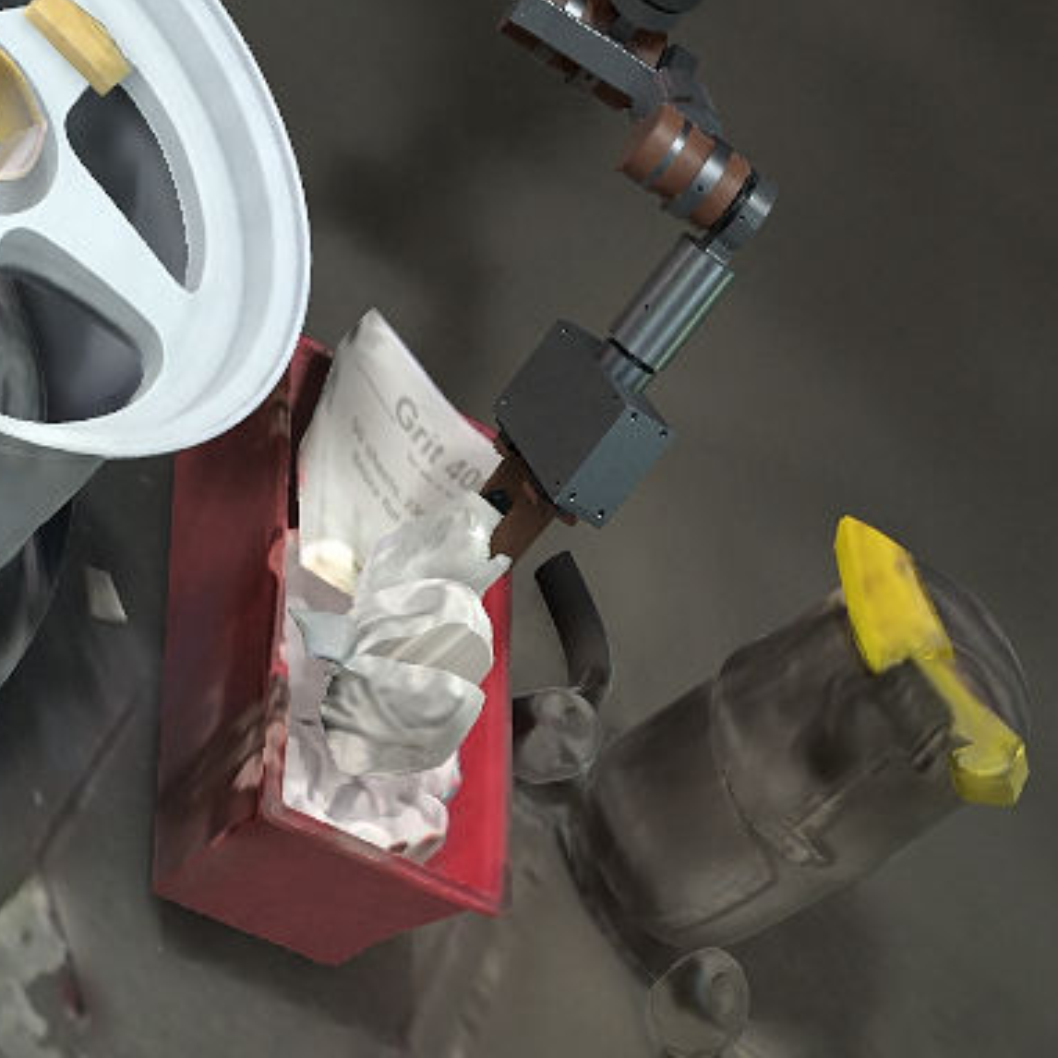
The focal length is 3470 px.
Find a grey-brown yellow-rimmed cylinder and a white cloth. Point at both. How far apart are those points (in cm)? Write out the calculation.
Grey-brown yellow-rimmed cylinder: at (732, 848), depth ≈ 259.8 cm
White cloth: at (408, 699), depth ≈ 231.6 cm
Offset in the image plane ≈ 27.0 cm
Depth offset = 259.8 − 231.6 = 28.2 cm
Straight-line distance = √(offset in the image plane² + depth offset²) = √(27.0² + 28.2²) = 39.0 cm
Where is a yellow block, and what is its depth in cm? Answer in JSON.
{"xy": [101, 51], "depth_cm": 214.3}
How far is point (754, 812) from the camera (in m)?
2.57
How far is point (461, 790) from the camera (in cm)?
242.3
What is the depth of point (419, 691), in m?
2.31
